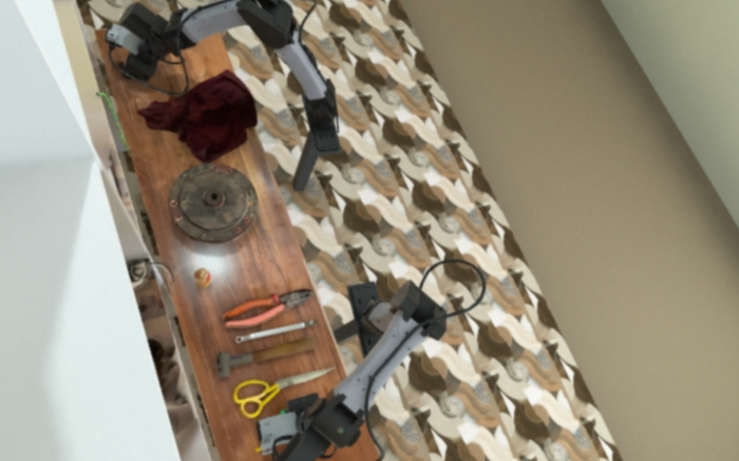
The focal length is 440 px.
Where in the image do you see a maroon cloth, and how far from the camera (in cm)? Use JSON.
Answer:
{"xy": [209, 126], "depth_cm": 124.1}

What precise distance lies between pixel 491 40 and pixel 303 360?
6.874 ft

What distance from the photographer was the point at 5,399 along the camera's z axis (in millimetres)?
408

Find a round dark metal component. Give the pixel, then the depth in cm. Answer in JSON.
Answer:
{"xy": [234, 210], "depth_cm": 111.0}

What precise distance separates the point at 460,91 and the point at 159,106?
1512 mm

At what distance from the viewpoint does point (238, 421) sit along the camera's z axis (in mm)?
1027

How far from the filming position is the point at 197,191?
3.595ft

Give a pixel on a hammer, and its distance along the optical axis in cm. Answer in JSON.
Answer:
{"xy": [277, 349], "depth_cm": 108.1}

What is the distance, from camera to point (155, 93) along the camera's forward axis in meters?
1.242

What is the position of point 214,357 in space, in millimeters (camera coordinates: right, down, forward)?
(-369, 303, 1058)

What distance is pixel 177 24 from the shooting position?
3.429 ft

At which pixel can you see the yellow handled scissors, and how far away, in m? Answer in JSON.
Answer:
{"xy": [256, 399], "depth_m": 1.045}

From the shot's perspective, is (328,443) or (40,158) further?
(328,443)

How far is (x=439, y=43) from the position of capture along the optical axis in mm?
2332

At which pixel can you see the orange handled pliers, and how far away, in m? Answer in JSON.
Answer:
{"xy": [296, 295], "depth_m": 1.153}

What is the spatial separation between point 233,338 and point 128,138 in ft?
1.961

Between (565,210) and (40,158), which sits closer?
(40,158)

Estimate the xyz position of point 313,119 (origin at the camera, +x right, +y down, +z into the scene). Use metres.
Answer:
(-0.170, -0.334, 1.344)

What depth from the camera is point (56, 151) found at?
1.566 feet

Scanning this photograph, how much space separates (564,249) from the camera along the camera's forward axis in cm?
211.6

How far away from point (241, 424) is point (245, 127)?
0.794 m

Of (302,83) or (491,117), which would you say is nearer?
(302,83)
